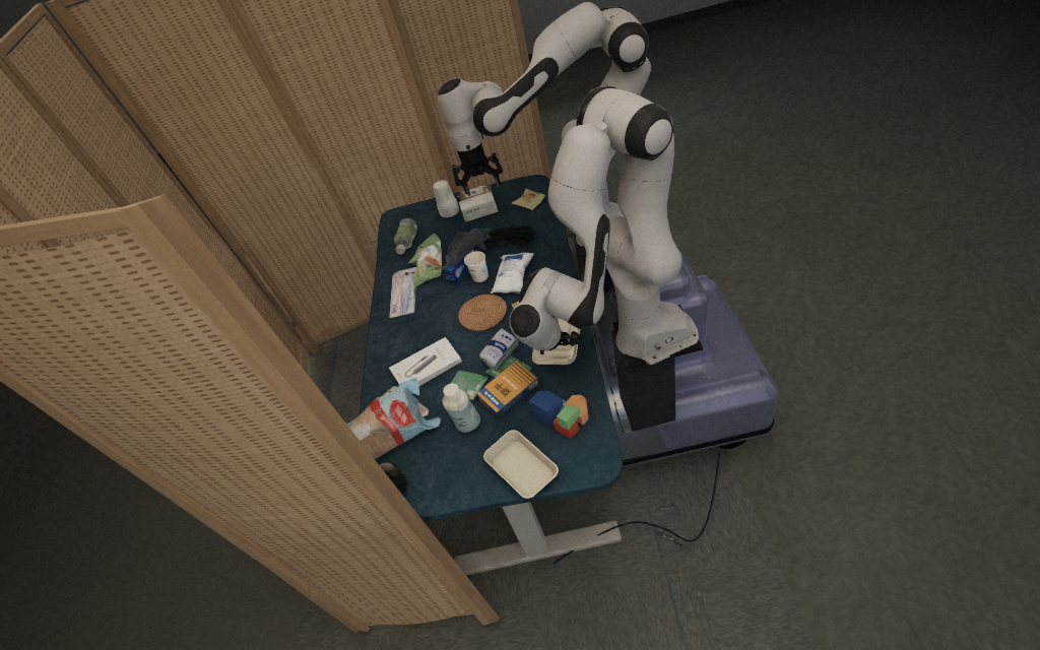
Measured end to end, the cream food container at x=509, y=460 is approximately 0.17 metres.
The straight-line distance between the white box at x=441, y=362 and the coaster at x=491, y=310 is 0.25 metres.
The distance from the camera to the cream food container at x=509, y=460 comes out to 1.45 metres.
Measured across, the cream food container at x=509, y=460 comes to 0.11 metres.
